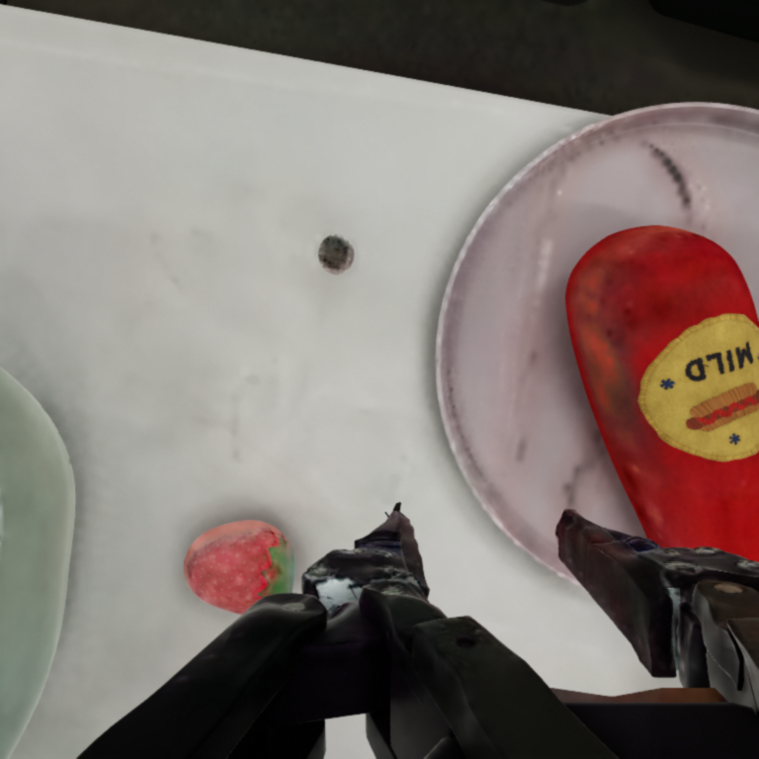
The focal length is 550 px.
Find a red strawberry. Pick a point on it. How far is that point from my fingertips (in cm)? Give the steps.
Where the fingertips would meet: pixel (481, 525), depth ≈ 19.0 cm
Red strawberry: pixel (234, 553), depth ≈ 28.4 cm
Ahead = object depth - fingertip depth = 28.4 - 19.0 = 9.4 cm
Right of the fingertips ≈ -11.0 cm
Down from the fingertips ≈ 3.9 cm
Distance = √(ahead² + right² + down²) = √(9.4² + (-11.0)² + 3.9²) = 15.0 cm
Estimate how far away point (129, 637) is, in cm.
32.9
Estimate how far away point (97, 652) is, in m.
0.33
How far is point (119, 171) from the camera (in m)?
0.32
